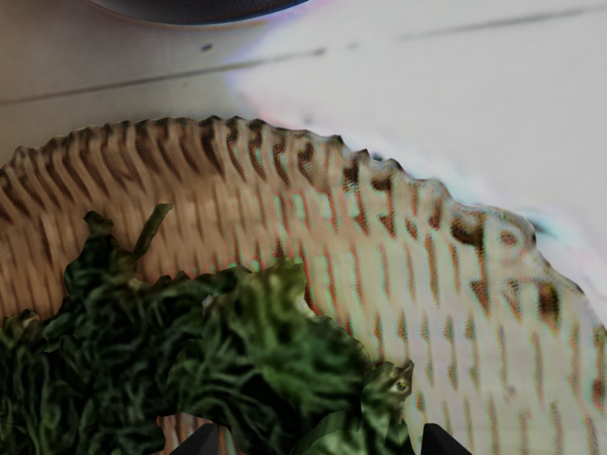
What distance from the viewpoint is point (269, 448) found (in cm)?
22.2

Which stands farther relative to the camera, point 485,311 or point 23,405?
point 23,405

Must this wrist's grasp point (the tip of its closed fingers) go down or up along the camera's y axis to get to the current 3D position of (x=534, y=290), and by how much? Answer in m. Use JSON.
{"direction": "up", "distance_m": 0.027}

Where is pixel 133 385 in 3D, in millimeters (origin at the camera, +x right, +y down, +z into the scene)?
(-97, 90, 245)

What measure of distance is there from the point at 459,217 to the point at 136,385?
0.196 metres

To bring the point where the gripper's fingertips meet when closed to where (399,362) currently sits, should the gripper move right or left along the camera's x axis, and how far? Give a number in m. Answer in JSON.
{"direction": "right", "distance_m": 0.042}

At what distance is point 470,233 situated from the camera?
7.04 inches

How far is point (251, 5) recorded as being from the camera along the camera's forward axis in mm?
215

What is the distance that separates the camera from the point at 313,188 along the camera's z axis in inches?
7.96

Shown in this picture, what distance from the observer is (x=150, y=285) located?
9.39 inches

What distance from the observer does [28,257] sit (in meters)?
0.271

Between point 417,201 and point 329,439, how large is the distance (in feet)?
0.361

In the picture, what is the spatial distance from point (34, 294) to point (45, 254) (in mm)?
30

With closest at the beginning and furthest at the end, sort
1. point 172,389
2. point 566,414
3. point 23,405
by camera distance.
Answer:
point 566,414 → point 172,389 → point 23,405

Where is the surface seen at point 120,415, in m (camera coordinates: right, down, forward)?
(-0.106, 0.109, 0.251)

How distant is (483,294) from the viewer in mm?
183

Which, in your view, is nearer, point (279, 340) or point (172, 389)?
point (279, 340)

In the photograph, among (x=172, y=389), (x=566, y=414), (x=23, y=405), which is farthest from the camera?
(x=23, y=405)

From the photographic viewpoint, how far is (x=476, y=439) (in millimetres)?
194

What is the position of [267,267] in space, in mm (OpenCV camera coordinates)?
(-19, 21, 223)

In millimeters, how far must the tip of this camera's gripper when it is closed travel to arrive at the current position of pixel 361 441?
106

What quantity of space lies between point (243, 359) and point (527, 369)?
0.416ft

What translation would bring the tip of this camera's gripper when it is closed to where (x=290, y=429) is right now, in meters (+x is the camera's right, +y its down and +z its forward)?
(-0.010, 0.048, 0.111)

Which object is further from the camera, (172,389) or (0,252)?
(0,252)

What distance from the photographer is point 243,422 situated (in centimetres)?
22.4

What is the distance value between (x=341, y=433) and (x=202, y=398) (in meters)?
0.076

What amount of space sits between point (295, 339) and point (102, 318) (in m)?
0.116
